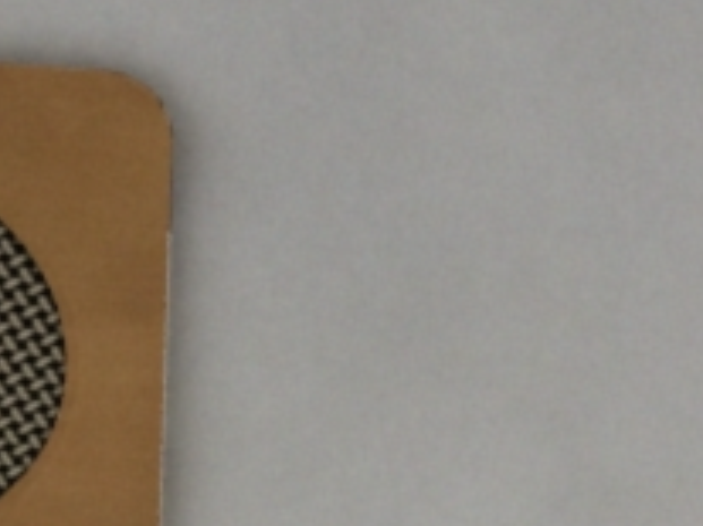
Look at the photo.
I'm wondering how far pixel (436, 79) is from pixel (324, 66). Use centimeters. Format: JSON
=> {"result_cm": 2.8}
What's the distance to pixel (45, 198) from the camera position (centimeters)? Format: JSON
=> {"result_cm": 36.0}
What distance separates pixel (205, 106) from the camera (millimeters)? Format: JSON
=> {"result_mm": 362}
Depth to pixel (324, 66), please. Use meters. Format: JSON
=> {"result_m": 0.359}
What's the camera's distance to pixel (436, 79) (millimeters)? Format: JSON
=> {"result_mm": 360}
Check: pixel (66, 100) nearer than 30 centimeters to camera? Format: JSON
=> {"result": false}
